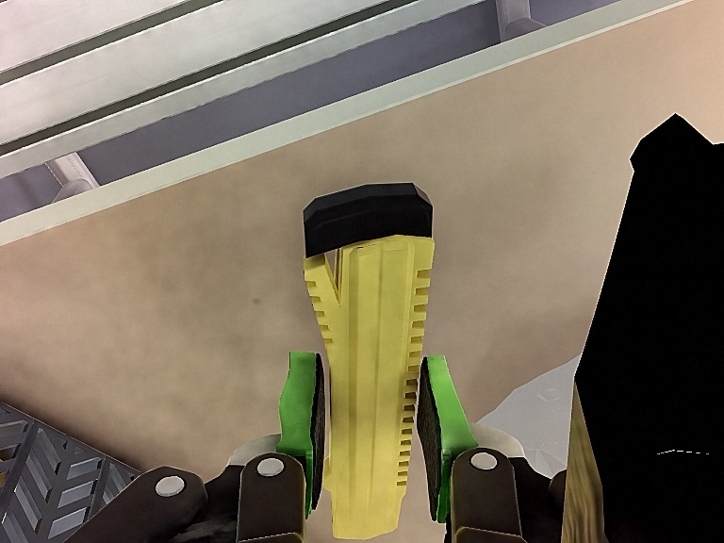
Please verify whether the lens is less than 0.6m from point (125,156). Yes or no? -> no
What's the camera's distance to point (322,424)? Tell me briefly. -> 0.137m, roughly.
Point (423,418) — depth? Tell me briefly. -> That's 0.141m.
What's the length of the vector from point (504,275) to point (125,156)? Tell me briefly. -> Estimated: 1.025m.
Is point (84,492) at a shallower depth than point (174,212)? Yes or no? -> no
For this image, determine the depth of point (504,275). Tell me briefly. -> Its depth is about 0.202m.
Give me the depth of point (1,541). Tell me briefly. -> Looks like 0.167m.
